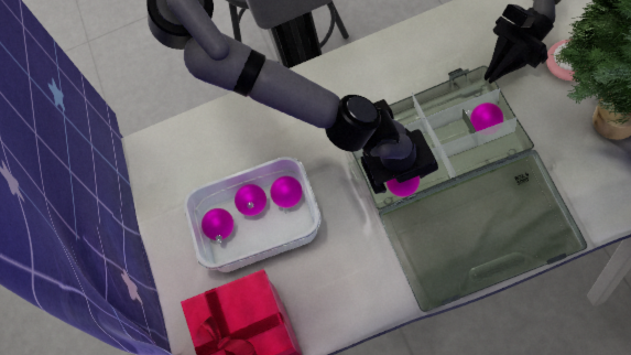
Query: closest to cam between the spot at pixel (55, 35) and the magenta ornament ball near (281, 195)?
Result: The magenta ornament ball near (281, 195) sits closer.
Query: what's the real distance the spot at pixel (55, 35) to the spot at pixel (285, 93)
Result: Roughly 6.4 ft.
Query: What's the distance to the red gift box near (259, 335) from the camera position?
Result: 3.5 ft or so.
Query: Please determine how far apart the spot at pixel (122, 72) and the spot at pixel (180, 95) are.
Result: Around 0.8 ft.
